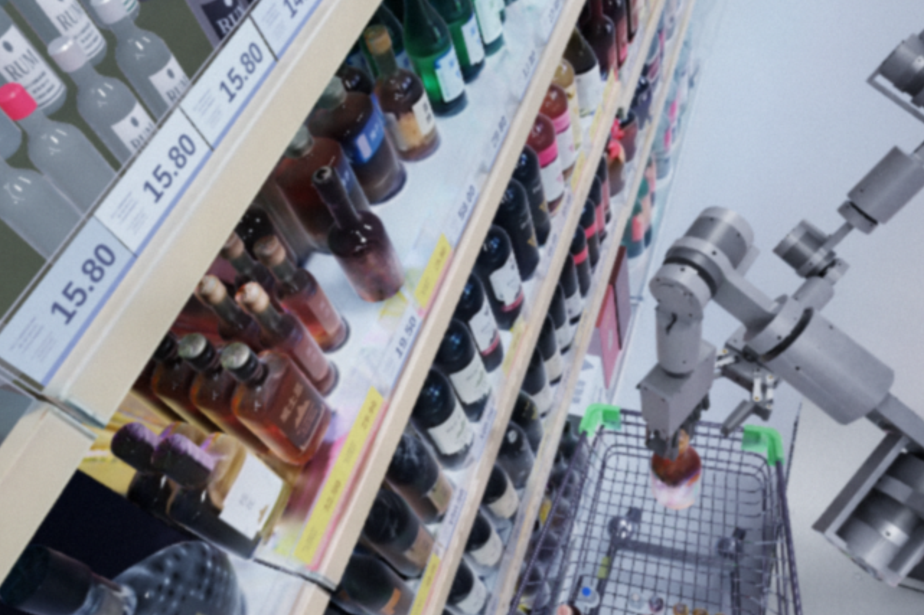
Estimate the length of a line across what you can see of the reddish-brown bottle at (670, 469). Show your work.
Real span ≈ 7.1 cm
Endpoints: (650, 469), (702, 469)
Span in the image = 702 - 650 = 52 px
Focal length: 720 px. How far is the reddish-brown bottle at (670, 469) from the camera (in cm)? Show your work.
Depth = focal length × real span / span in the image = 720 × 7.1 / 52 = 98.3 cm
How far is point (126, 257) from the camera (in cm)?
43.6
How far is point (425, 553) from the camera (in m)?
1.01
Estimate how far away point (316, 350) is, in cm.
77.6
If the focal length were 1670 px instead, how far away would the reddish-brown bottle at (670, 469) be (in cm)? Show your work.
Depth = focal length × real span / span in the image = 1670 × 7.1 / 52 = 228.0 cm
